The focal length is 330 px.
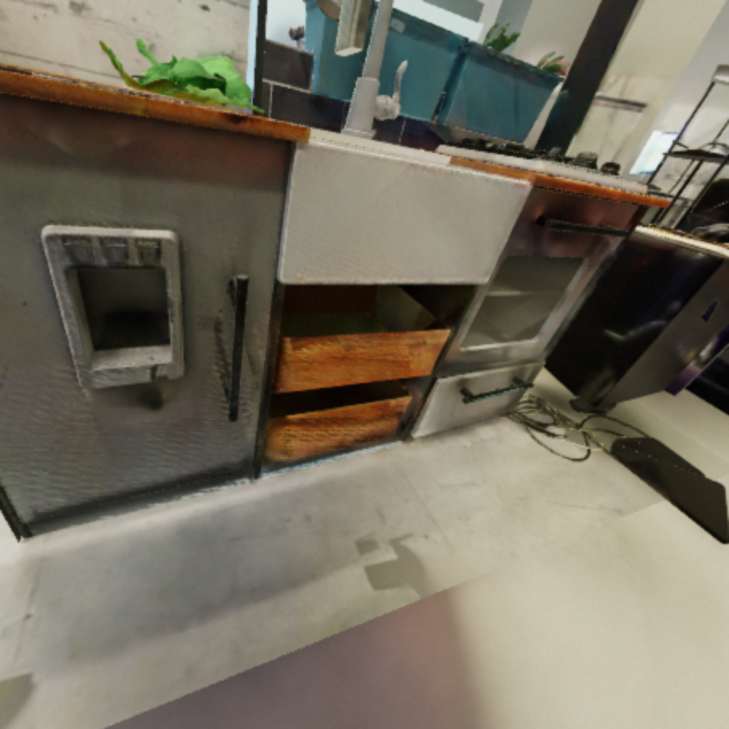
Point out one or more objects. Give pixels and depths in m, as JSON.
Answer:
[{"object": "oven door", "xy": [557, 240], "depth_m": 0.608}, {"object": "white sink", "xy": [337, 190], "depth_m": 0.327}, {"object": "oven drawer", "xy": [456, 407], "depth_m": 0.772}]

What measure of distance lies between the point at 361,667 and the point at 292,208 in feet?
1.872

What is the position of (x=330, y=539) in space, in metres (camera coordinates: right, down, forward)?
(-0.069, 0.281, 0.577)

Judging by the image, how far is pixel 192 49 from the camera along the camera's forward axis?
13.56 inches

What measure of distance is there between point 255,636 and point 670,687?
0.579 meters

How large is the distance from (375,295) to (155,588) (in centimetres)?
65.8

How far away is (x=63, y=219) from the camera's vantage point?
226 mm

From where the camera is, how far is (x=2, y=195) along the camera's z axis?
19.6 centimetres

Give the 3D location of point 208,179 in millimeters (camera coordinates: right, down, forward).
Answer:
(-150, -178, 266)

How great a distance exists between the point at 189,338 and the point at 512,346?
0.663 metres

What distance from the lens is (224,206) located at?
28.8 centimetres

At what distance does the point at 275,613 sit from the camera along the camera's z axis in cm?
47.6

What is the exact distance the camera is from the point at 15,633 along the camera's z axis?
36.4 cm

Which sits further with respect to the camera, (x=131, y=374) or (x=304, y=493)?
(x=304, y=493)

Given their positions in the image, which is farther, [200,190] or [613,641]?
[613,641]

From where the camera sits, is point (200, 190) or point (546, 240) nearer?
point (200, 190)

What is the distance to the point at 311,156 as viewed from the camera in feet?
0.956

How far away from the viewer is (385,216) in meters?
0.377
